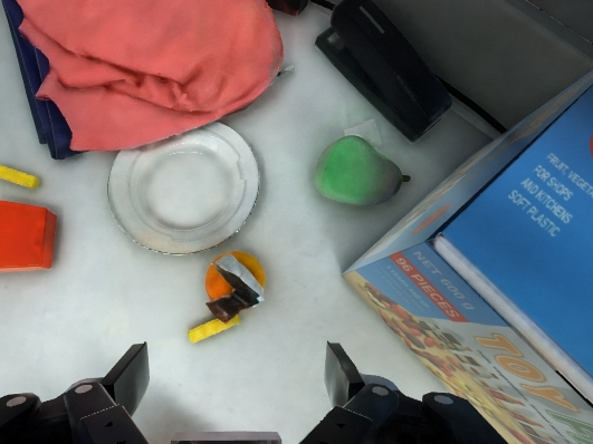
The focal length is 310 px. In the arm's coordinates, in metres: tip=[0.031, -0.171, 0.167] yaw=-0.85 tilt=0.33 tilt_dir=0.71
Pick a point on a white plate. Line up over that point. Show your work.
White plate: pixel (189, 199)
Spot straight below the gripper: (244, 333)
Offset right in the picture ≈ -0.059 m
Offset up in the picture ≈ 0.140 m
Picture right, in the arm's axes = (cos(yaw), sin(yaw)) = (cos(-0.85), sin(-0.85)) = (0.660, -0.751)
Picture up, in the arm's axes = (-sin(yaw), cos(yaw)) = (0.751, 0.660)
Move = offset right × picture right + offset up × picture up = -0.059 × (0.660, -0.751) + 0.140 × (0.751, 0.660) = (0.066, 0.137) m
Target = tip + move = (0.031, -0.171) + (0.066, 0.137) = (0.097, -0.034) m
Distance to move = √(0.066² + 0.137²) = 0.152 m
Lined up already (within 0.02 m)? 0.152 ≥ 0.02, so no
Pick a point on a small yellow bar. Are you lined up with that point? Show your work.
Small yellow bar: pixel (15, 175)
Spot straight below the gripper: (244, 333)
Offset right in the picture ≈ -0.243 m
Offset up in the picture ≈ 0.164 m
Picture right, in the arm's axes = (cos(yaw), sin(yaw)) = (cos(-0.85), sin(-0.85)) = (0.660, -0.751)
Picture up, in the arm's axes = (-sin(yaw), cos(yaw)) = (0.751, 0.660)
Move = offset right × picture right + offset up × picture up = -0.243 × (0.660, -0.751) + 0.164 × (0.751, 0.660) = (-0.037, 0.291) m
Target = tip + move = (0.031, -0.171) + (-0.037, 0.291) = (-0.006, 0.120) m
Distance to move = √((-0.037)² + 0.291²) = 0.293 m
Lined up (within 0.02 m)? 0.293 ≥ 0.02, so no
